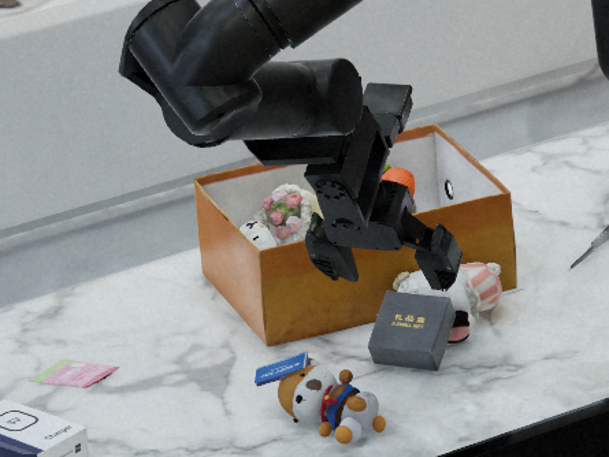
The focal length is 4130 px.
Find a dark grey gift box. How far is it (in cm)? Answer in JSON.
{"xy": [400, 337], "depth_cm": 432.2}
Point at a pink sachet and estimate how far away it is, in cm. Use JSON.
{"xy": [92, 371], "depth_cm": 436.7}
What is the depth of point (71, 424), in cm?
419.6
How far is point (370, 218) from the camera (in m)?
4.154
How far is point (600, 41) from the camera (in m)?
3.930
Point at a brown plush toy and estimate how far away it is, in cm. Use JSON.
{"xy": [349, 419], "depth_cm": 418.5}
